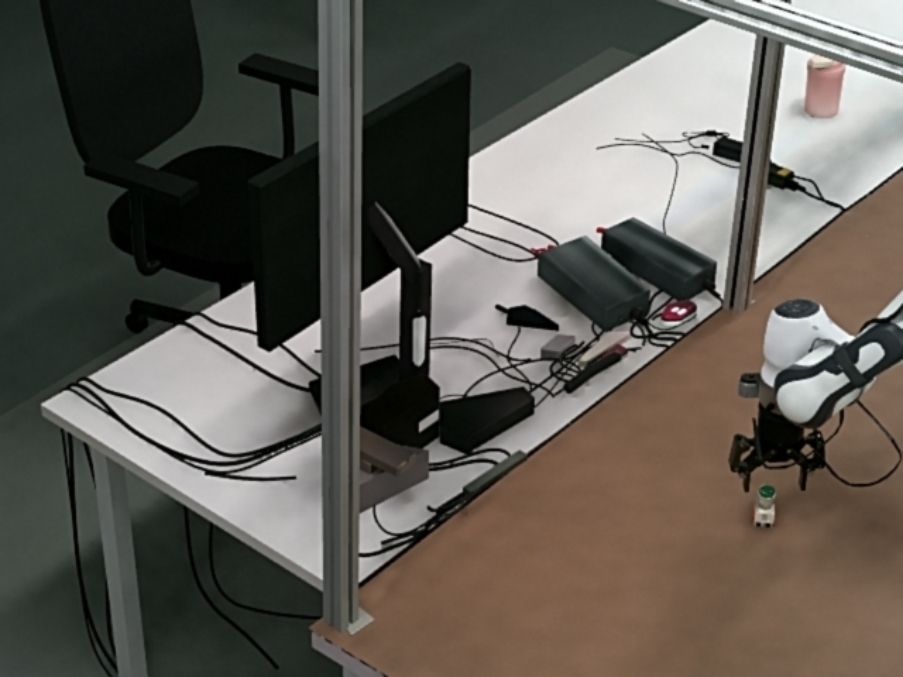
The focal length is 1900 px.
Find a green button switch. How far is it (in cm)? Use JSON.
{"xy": [764, 514], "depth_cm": 310.2}
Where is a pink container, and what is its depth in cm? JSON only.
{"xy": [816, 83], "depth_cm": 427.1}
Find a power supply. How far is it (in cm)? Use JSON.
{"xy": [637, 246], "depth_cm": 373.8}
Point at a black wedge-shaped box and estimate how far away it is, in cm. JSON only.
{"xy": [474, 415], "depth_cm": 331.0}
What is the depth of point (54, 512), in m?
4.248
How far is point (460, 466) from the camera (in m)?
3.252
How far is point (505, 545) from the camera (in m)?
3.080
